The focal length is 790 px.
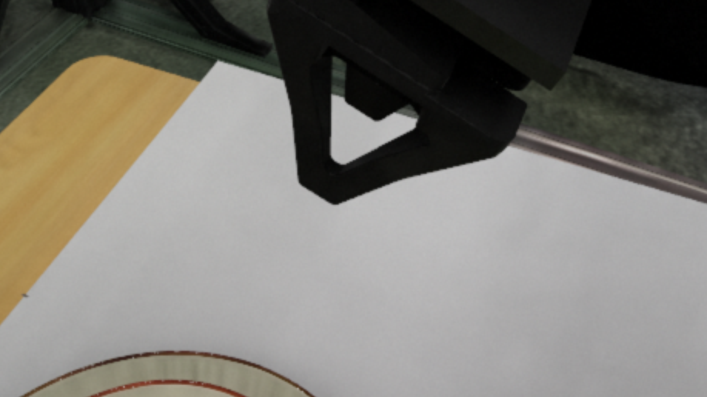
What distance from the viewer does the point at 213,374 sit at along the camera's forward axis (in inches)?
13.49

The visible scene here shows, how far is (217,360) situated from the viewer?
0.341 metres

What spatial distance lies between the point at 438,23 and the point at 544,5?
0.096 ft

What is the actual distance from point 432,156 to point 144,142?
0.330 m

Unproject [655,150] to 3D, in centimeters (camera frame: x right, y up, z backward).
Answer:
(53.7, 8.6, -136.4)

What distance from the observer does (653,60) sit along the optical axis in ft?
4.319

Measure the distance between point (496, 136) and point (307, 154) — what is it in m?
0.069

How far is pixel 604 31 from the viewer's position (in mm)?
1314

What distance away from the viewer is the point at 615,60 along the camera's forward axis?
1.331m

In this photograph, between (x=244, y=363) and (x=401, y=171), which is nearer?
(x=401, y=171)

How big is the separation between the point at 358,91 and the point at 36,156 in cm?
28.5

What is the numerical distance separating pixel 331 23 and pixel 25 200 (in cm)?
33.6

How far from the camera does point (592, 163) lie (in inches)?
51.45

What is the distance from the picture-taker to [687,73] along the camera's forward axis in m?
1.317

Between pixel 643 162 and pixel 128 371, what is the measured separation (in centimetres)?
117.7

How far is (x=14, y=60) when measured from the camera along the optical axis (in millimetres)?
1420

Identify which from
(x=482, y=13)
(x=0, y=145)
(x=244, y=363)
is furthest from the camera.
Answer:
(x=0, y=145)

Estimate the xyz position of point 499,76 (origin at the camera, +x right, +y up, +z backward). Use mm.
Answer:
(36, 30, -192)

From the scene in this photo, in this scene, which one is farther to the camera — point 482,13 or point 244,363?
point 244,363

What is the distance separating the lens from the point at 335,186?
0.241 metres

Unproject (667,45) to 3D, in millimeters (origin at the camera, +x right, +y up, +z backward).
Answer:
(536, 262, -1305)

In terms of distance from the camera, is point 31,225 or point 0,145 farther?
point 0,145

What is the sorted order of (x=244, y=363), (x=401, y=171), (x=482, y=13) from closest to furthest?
(x=482, y=13) → (x=401, y=171) → (x=244, y=363)
